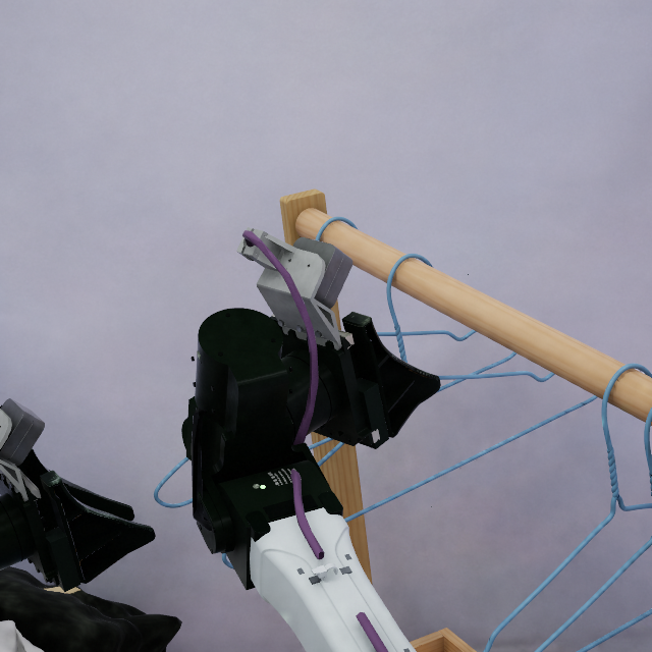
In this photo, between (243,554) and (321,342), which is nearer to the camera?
(243,554)

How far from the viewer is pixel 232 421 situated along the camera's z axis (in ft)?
3.60

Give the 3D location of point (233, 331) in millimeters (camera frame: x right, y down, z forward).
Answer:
(-62, 4, 1103)

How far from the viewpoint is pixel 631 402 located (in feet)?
3.64

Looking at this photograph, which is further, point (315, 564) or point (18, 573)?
point (18, 573)

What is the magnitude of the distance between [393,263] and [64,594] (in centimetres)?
57.0

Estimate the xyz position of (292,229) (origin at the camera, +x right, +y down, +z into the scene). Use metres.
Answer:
(-0.030, -0.087, 1.487)

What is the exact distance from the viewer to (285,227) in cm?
149.2

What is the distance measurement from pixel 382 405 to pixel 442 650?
2.077 ft

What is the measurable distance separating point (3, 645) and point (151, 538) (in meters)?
0.28

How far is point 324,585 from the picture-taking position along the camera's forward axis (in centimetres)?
102.7

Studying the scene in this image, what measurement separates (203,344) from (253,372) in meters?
0.04

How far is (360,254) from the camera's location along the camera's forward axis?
4.578 ft

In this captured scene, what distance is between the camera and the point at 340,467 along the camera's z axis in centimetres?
159.9

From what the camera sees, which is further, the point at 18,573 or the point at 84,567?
the point at 18,573

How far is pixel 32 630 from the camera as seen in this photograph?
1.62 meters

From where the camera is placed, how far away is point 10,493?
136.3cm

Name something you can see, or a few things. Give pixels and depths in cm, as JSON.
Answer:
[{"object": "blue hanger", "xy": [590, 536], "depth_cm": 115.8}, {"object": "wooden clothes rack", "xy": [577, 361], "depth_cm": 115.9}]
